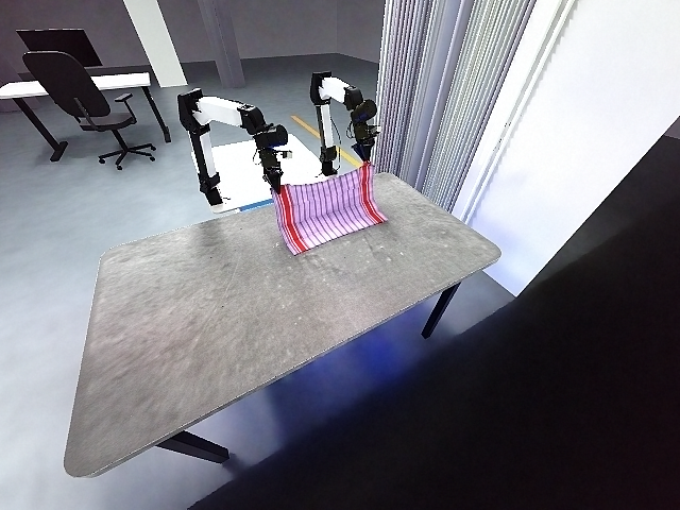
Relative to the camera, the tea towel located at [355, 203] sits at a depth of 3.6 ft.
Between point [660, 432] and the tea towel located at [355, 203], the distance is 6.0 ft.
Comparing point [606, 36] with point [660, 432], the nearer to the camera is point [606, 36].
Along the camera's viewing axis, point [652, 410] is 4.0 ft out.
